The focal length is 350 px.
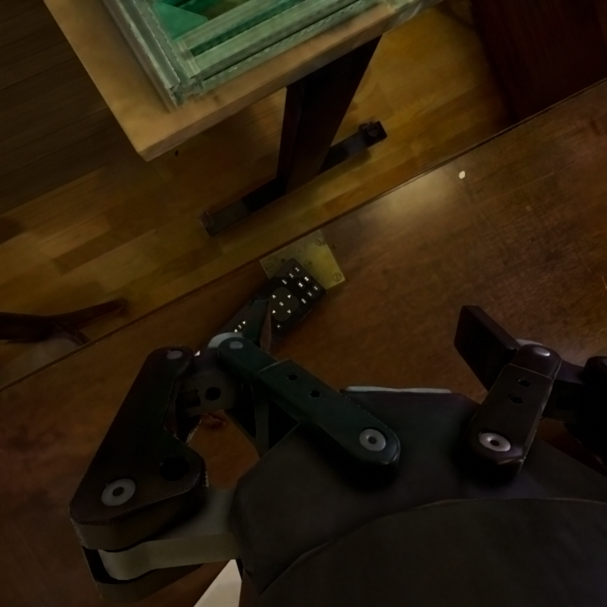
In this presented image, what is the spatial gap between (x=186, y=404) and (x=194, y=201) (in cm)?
114.3

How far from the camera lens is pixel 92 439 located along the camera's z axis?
1.258 feet

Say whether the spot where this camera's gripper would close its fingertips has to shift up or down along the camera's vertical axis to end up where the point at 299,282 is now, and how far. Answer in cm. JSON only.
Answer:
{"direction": "up", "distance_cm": 2.6}

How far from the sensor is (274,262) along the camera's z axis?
1.310 ft

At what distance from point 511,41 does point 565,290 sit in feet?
3.820

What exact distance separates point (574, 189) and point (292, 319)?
38.4 cm

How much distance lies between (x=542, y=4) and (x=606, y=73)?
28.4cm

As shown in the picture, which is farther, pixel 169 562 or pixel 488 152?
pixel 488 152

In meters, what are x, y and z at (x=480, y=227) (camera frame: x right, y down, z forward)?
(0.213, -0.092, 0.422)

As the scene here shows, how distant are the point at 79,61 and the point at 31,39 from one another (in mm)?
146

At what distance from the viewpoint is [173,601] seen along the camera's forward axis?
39.3 centimetres

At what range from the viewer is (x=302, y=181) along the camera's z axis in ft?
3.341

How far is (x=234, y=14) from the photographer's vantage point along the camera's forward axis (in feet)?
1.104

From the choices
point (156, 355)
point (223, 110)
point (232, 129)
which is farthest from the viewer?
point (232, 129)

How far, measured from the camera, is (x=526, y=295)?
0.429 meters

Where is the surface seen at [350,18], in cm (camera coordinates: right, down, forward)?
(5.2, -31.5, 38.7)

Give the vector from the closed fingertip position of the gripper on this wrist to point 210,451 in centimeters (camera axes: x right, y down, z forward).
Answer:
(-13.3, 16.4, 22.3)

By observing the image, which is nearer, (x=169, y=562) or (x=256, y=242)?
(x=169, y=562)

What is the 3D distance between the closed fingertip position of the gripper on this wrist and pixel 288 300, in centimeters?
20.6

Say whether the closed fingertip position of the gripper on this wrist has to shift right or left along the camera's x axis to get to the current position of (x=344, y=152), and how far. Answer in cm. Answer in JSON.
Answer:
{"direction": "right", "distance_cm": 10.0}

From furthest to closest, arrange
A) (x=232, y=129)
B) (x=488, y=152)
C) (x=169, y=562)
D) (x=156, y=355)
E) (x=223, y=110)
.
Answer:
(x=232, y=129) > (x=488, y=152) > (x=223, y=110) > (x=156, y=355) > (x=169, y=562)

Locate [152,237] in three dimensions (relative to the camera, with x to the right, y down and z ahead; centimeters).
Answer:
(-49.1, -21.4, 113.6)

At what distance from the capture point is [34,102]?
107.7 cm

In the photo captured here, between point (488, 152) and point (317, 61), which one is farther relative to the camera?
point (488, 152)

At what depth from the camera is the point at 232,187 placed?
1158 millimetres

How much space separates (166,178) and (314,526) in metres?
1.242

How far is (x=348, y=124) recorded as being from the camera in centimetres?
119.4
